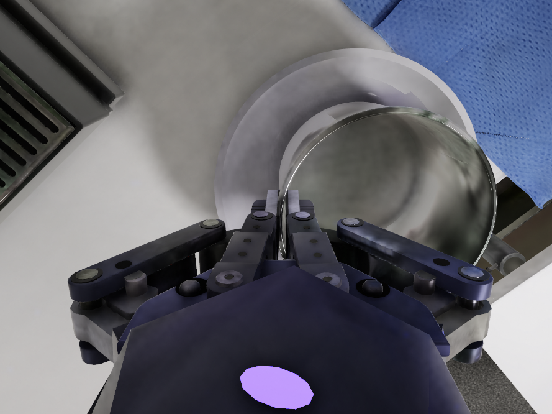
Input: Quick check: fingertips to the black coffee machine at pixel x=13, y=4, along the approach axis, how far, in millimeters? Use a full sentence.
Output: Along the tool axis, the black coffee machine at pixel x=13, y=4 sits beyond the tool tip by 41 millimeters.
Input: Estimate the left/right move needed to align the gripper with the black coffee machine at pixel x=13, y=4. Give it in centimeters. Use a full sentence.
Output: Relative to the jaws, the side-to-side position of the black coffee machine at pixel x=13, y=4 is 14.4 centimeters left.
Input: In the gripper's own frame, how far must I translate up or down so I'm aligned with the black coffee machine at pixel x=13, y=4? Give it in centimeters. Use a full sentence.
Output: For the arm to point straight at the black coffee machine at pixel x=13, y=4, its up/down shift in the end effector's frame is 10.1 centimeters up.
